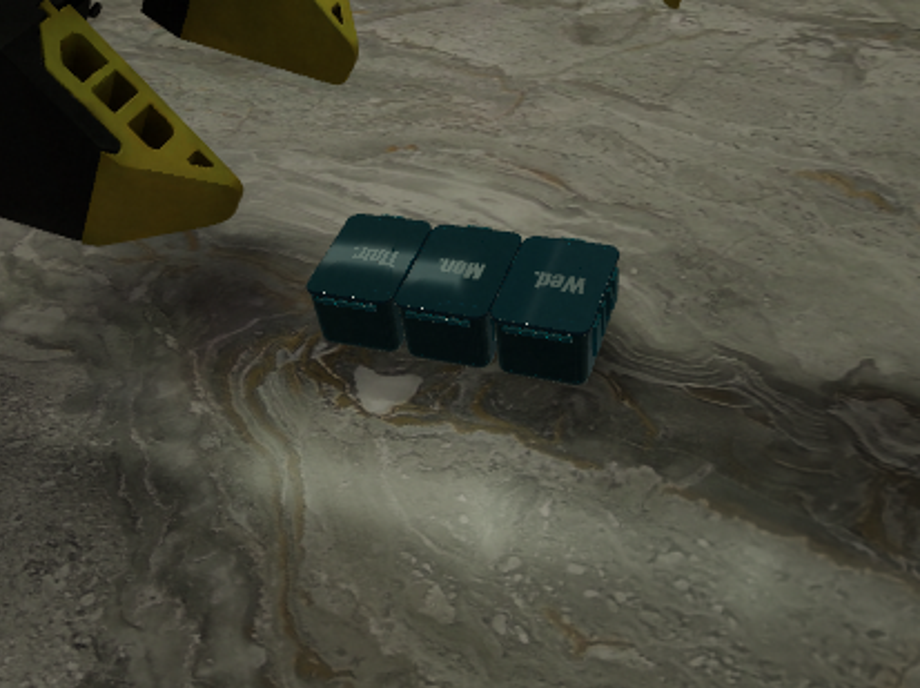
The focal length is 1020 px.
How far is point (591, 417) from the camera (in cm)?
28.3
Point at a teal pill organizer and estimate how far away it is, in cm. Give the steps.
Location: (364, 290)
Opposite edges: (318, 266), (609, 318)
Apparent size = √((609 - 318)² + (318 - 266)²) = 296 px
True size ≈ 8.8 cm
Distance from the camera = focal length · true size / apparent size = 1020 · 8.8 / 296 = 30.3 cm
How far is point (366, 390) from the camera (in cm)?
30.5
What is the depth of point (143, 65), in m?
0.480
